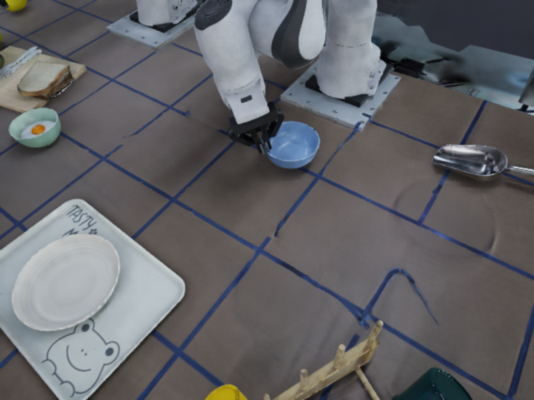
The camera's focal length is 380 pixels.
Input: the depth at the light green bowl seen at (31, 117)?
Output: Approx. 0.998 meters
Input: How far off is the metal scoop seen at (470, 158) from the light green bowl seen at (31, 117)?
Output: Approx. 1.111 meters
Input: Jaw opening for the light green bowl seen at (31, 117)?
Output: Approx. 0.119 meters
